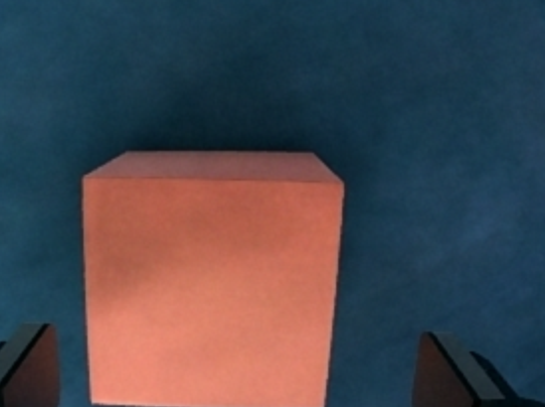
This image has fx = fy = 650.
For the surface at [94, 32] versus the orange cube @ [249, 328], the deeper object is the surface at [94, 32].
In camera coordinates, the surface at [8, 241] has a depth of 24.3cm.
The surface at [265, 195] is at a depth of 17.6cm.
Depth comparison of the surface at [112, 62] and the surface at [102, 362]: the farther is the surface at [112, 62].
